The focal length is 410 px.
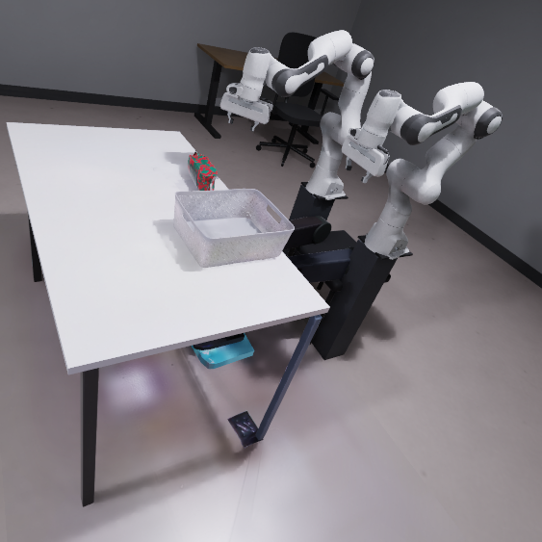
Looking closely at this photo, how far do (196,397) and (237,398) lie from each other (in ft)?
0.60

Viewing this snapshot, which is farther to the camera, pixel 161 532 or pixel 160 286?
pixel 161 532

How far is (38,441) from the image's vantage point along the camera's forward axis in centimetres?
150.5

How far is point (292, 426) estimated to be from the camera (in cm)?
183.6

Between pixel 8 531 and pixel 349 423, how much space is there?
1.35 meters

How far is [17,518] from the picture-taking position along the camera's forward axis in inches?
51.68

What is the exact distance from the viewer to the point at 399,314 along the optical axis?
2701mm

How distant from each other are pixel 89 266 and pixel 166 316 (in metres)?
0.29

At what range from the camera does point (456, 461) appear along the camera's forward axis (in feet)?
6.32

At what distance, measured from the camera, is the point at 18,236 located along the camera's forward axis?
7.598ft

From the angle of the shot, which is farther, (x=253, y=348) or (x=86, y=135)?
(x=253, y=348)

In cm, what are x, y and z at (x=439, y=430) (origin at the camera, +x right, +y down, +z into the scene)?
(82.2, 78.0, 204.1)

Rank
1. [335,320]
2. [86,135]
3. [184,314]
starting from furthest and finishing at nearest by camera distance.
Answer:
1. [335,320]
2. [86,135]
3. [184,314]

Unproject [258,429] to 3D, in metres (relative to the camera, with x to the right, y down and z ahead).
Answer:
(-0.053, 0.659, 1.728)

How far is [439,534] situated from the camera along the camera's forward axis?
5.378 feet

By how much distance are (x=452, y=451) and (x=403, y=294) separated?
1.16 meters

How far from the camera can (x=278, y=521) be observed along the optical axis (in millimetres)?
1517

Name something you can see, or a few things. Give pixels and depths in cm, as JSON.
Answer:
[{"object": "gray plastic basket", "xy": [225, 241], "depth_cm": 127.6}]
